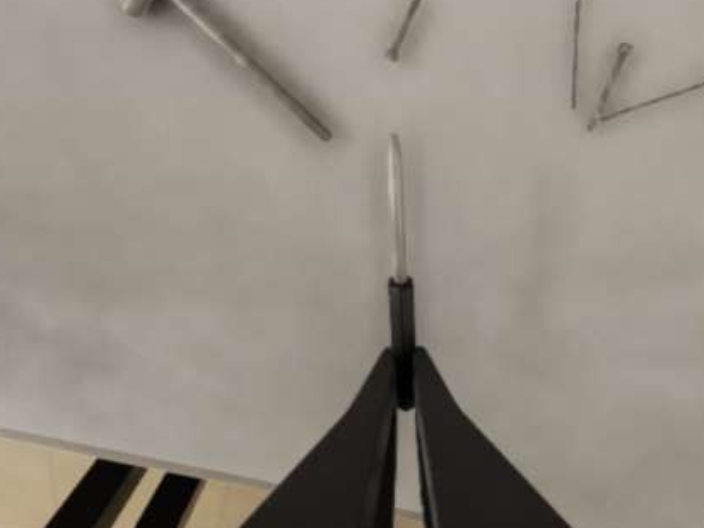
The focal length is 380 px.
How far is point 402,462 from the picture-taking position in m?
0.17

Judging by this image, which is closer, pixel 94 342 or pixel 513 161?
pixel 513 161

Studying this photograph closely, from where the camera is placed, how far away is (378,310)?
0.429 feet

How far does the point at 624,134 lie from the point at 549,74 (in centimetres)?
2.7

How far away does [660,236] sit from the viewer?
0.10m

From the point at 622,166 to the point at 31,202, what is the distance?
0.17 m

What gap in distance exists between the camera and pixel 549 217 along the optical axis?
4.12 inches

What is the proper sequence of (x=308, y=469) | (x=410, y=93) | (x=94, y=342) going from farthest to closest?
(x=94, y=342), (x=410, y=93), (x=308, y=469)

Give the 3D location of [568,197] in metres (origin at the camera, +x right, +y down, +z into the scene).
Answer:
(0.065, -0.020, 0.101)

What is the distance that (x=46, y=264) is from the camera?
0.458ft

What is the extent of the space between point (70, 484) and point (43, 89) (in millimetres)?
1948

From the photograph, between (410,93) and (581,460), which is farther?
(581,460)

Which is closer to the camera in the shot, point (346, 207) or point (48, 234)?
point (346, 207)

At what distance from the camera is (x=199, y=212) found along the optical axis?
0.12 meters

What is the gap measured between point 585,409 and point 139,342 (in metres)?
0.17

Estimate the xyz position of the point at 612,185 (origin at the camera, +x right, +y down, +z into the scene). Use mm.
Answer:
(77, -23, 97)

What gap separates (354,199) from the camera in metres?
0.11

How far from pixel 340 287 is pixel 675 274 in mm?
110

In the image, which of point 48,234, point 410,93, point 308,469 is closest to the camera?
point 308,469

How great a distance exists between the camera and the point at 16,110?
11.5cm

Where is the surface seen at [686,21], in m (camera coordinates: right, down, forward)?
(0.081, -0.058, 0.075)

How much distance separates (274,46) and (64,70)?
2.09 inches

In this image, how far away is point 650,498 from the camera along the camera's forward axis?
16.5cm
